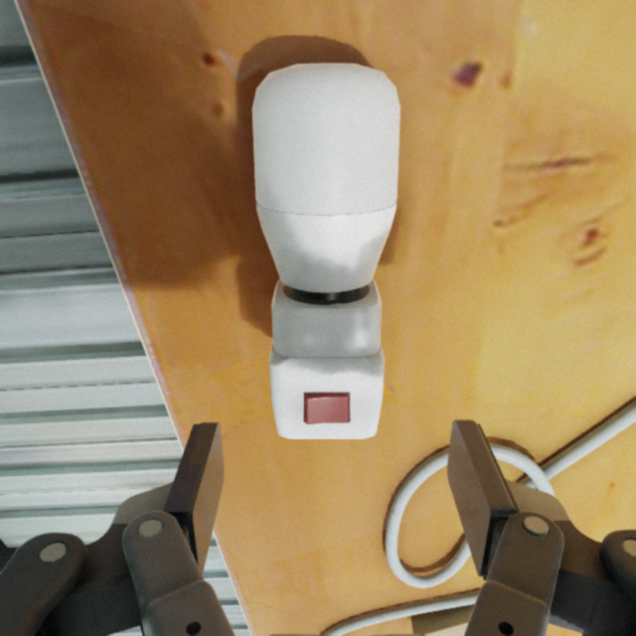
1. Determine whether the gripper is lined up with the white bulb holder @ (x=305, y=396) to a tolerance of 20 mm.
Yes.
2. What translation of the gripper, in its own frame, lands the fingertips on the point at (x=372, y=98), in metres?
0.010 m right; 0.095 m up; 0.031 m forward.
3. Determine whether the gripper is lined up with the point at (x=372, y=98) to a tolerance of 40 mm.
No.
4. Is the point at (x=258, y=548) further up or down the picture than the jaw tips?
Down.
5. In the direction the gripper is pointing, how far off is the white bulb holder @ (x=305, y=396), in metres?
Approximately 0.024 m.
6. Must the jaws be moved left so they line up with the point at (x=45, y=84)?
Yes.
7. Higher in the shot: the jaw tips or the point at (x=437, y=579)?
The jaw tips.
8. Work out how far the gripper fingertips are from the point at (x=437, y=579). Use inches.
Approximately 10.8 in.
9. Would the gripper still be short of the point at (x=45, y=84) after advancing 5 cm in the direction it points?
Yes.
